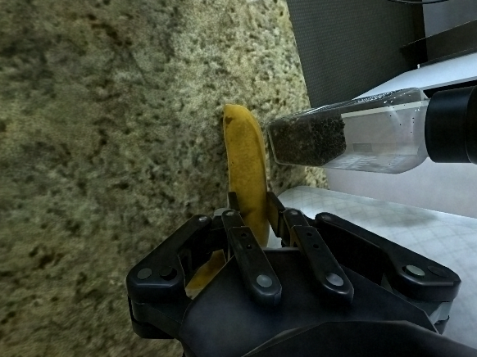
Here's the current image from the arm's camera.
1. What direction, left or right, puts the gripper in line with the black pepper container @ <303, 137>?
right
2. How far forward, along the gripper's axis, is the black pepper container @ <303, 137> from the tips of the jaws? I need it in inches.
1.2
